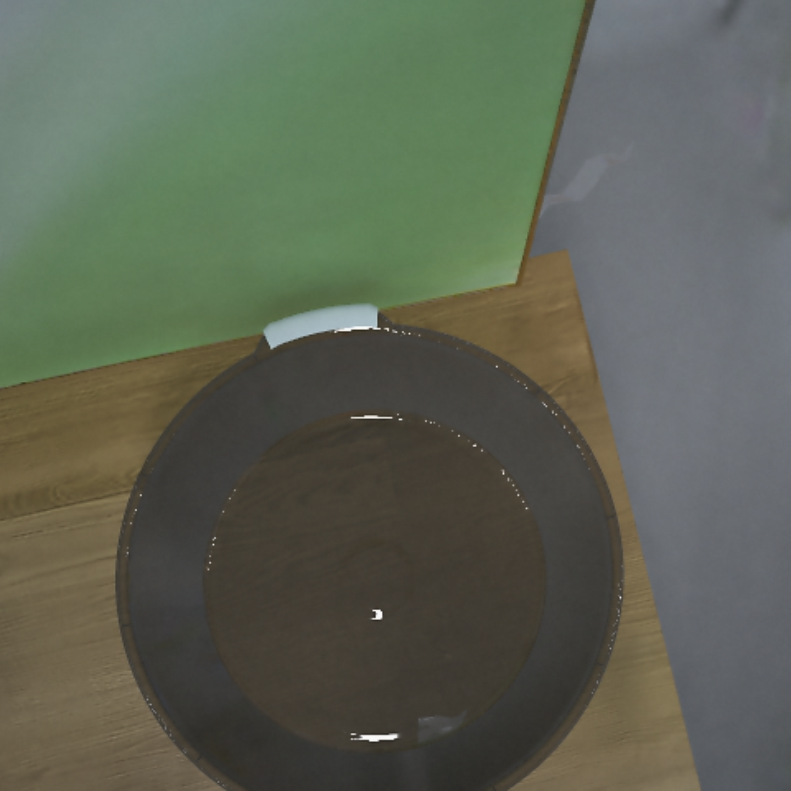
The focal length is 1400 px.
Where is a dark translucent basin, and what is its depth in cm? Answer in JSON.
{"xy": [335, 493], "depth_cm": 118.6}
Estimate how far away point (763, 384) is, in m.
1.966
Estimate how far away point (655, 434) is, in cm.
194.3
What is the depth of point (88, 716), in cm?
114.4
